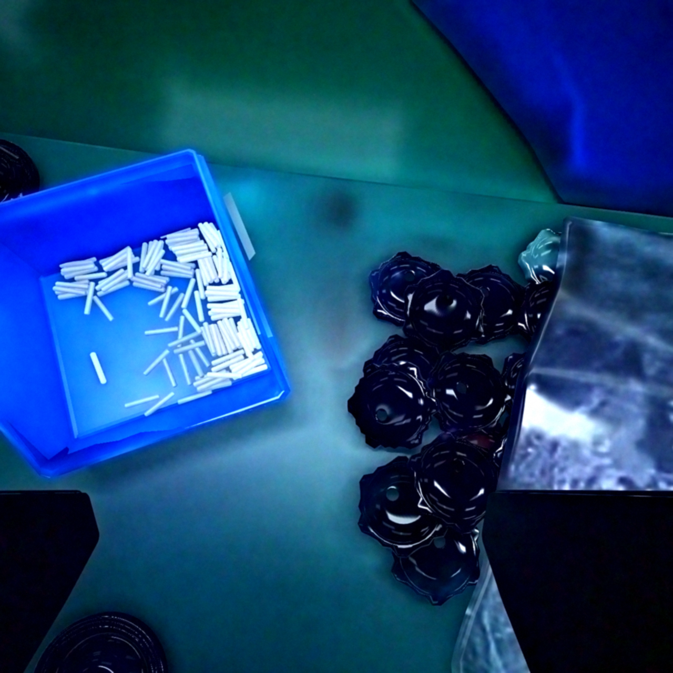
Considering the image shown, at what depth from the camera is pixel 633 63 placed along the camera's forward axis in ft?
1.177

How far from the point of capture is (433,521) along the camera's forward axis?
0.248 metres

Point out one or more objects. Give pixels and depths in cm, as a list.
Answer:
- black scalloped disc [436,326]: 27.4 cm

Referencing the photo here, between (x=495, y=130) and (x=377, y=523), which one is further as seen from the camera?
(x=495, y=130)

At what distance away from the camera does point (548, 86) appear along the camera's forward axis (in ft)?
1.165

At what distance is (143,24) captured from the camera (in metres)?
0.390

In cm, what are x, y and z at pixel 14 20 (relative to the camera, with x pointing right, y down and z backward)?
(-24.8, -24.3, -38.9)

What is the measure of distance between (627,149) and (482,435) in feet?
0.749

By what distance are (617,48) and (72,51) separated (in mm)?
400

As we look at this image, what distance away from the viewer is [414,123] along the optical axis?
0.368 m

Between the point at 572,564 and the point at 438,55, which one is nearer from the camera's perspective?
the point at 572,564

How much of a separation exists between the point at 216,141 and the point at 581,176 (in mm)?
254

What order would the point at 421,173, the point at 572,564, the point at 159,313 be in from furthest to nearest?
the point at 421,173, the point at 159,313, the point at 572,564

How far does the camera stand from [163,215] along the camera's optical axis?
287 millimetres

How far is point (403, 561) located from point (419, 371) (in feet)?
0.314

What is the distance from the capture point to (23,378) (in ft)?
0.793

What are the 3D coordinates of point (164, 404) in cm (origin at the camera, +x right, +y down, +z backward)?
(-9.4, 3.7, -27.8)

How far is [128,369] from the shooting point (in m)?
0.283
